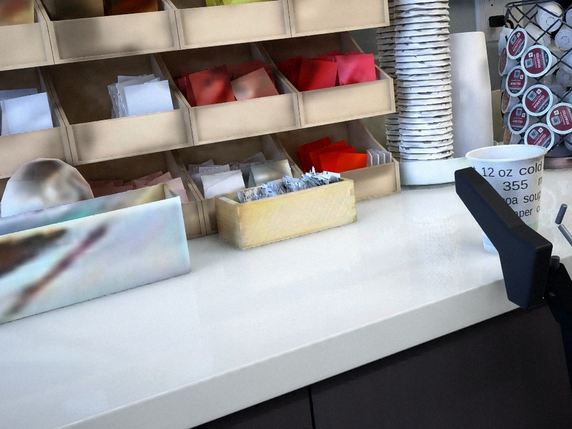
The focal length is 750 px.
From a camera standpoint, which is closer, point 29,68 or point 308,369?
point 308,369

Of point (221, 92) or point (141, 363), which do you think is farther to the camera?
point (221, 92)

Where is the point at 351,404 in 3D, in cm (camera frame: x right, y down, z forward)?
(6.3, 18.2, 71.1)

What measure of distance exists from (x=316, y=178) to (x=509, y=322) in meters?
0.358

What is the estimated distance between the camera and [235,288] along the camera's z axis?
0.834 meters

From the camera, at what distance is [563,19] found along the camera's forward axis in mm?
1357

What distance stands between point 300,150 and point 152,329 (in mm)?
553

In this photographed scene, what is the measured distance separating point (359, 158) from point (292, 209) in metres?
0.224

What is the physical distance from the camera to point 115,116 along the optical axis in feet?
3.636

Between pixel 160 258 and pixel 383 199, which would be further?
pixel 383 199

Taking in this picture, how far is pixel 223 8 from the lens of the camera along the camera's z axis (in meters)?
1.015

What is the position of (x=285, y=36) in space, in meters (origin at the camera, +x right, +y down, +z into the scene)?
(-0.001, -0.252, 1.053)

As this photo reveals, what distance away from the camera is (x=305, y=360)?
66.7 cm

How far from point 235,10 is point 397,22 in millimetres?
281

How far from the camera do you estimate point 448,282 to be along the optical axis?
77.1 cm

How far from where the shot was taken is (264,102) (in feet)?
3.495

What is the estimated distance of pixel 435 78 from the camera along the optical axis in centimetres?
115.2
